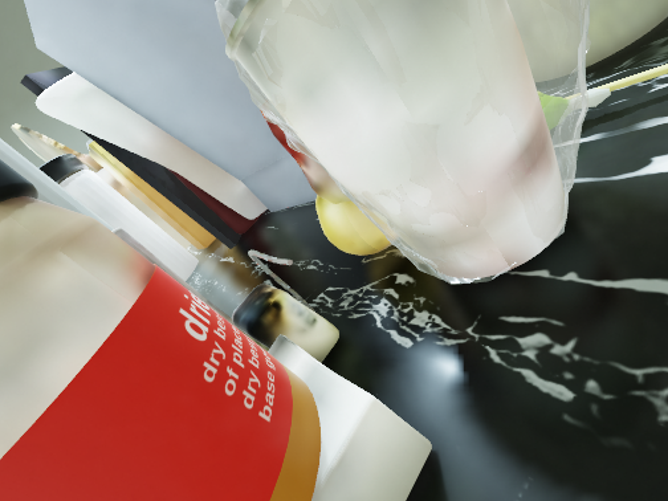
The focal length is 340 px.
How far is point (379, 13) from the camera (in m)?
0.086
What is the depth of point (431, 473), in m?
0.105
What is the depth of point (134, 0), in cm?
22.4
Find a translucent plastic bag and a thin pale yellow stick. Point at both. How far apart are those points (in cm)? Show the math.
Translucent plastic bag: pixel (424, 96), depth ≈ 9.7 cm
Thin pale yellow stick: pixel (602, 92), depth ≈ 16.0 cm
Gap in the image plane ≈ 10.5 cm
Depth gap = 16.0 − 9.7 = 6.3 cm
Distance = √(gap in the image plane² + depth gap²) = √(10.5² + 6.3²) = 12.2 cm
